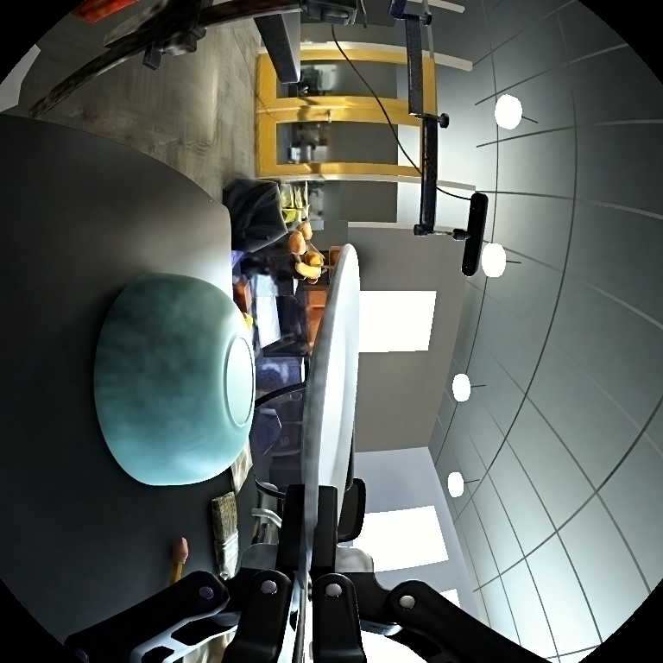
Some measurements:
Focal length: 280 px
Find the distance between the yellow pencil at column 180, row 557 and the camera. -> About 6.2 in.
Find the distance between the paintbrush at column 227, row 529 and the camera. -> About 10.2 in.
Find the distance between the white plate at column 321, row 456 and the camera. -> About 5.7 in.
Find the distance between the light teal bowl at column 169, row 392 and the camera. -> About 5.2 in.
